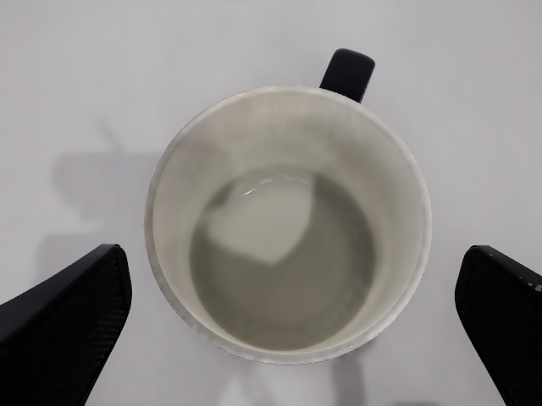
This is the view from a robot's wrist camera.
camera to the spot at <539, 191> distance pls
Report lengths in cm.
about 20.9 cm
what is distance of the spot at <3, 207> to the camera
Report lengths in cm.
about 20.8 cm
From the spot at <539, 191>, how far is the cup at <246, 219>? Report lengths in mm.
about 155 mm
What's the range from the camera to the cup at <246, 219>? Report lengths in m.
about 0.200 m
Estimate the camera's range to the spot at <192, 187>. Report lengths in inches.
about 6.2 in
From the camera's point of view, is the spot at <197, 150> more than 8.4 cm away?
yes
